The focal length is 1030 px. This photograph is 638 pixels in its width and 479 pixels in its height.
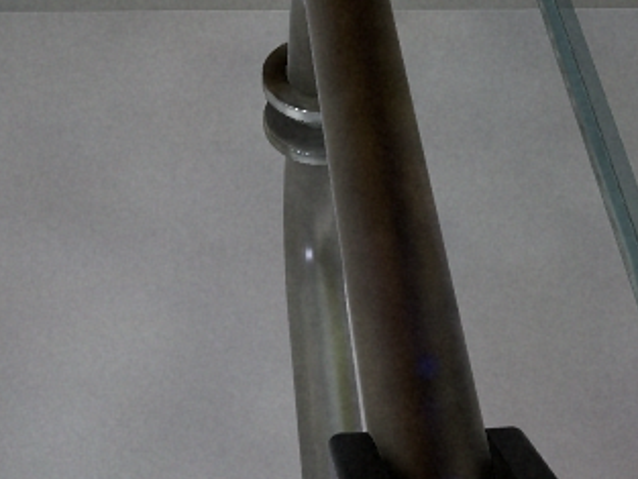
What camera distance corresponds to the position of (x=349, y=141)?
0.196m

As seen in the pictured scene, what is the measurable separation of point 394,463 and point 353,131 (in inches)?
2.69

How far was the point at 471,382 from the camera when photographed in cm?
16.7

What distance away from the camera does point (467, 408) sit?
16.1cm

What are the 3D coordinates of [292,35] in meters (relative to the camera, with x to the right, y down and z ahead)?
(-0.007, -0.053, 0.273)

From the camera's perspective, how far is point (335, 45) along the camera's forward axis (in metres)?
0.213

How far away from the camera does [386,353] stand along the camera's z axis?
166 millimetres

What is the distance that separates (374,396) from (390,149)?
0.050 metres

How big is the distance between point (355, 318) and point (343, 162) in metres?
0.034

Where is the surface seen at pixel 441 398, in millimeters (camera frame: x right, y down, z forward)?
(19, 25, 160)

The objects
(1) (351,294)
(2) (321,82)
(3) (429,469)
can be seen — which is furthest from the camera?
(2) (321,82)

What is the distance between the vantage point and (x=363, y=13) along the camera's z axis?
21.7cm

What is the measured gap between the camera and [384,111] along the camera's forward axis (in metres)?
0.199

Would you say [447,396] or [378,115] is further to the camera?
[378,115]

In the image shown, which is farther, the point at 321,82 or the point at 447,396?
the point at 321,82

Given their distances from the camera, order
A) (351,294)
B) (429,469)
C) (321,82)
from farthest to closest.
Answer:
(321,82), (351,294), (429,469)

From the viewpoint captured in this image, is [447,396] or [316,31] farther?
[316,31]

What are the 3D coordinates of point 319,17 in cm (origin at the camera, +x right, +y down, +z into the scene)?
(0.0, -4.7, 22.1)

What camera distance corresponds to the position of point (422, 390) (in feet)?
0.526

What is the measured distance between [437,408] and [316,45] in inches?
3.60

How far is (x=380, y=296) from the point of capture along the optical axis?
6.82 inches

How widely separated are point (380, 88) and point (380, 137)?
13 mm
